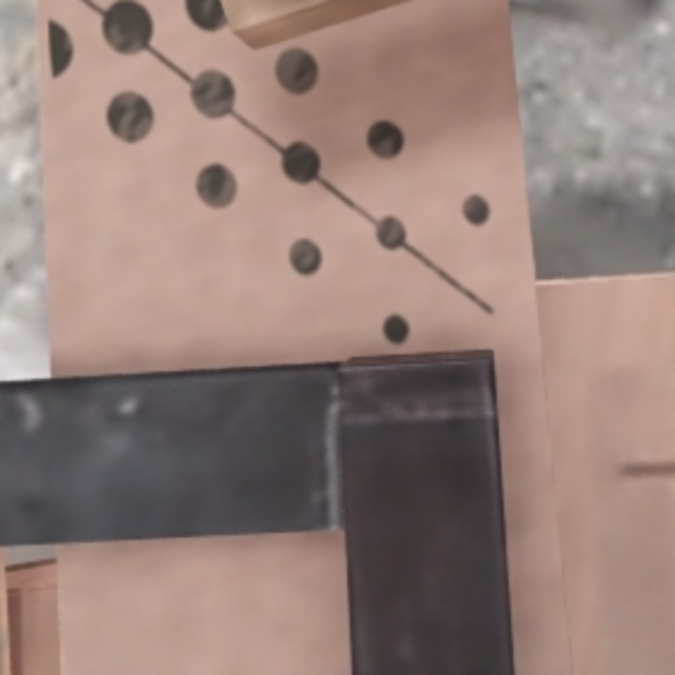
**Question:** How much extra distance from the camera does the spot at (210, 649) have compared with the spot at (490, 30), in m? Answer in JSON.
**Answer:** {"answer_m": 0.038}

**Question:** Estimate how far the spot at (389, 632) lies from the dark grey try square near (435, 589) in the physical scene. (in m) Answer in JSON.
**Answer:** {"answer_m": 0.013}

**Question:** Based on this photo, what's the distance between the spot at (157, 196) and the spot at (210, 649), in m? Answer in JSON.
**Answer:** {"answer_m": 0.105}

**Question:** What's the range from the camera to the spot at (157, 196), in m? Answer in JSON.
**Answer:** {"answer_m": 0.160}

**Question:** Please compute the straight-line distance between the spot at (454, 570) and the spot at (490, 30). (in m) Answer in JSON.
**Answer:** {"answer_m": 0.120}

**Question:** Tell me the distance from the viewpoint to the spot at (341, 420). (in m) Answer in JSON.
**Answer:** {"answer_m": 0.145}

